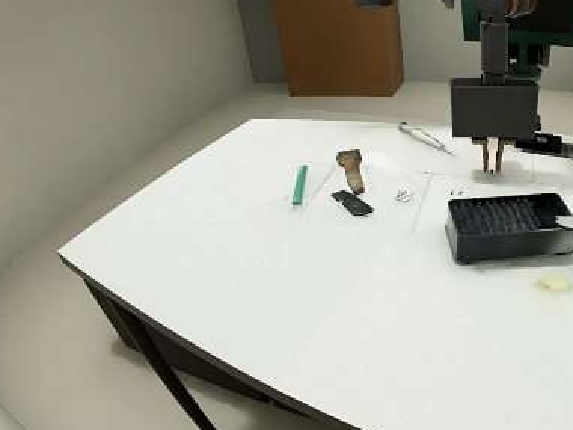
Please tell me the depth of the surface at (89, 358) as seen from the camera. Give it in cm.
159 cm
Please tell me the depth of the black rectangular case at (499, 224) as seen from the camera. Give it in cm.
50 cm
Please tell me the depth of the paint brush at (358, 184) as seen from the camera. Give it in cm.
70 cm
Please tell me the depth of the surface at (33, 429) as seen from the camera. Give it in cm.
131 cm
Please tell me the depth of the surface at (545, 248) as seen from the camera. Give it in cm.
47 cm
